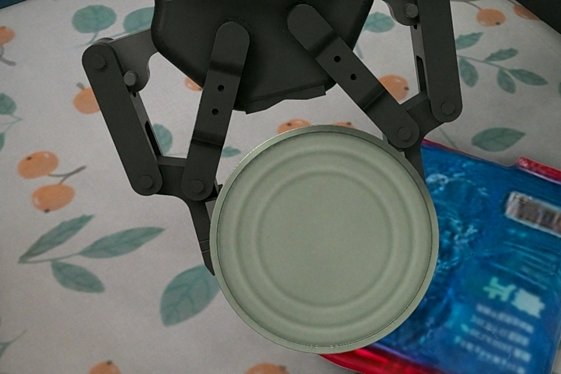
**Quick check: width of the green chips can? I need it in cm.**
about 6.6 centimetres

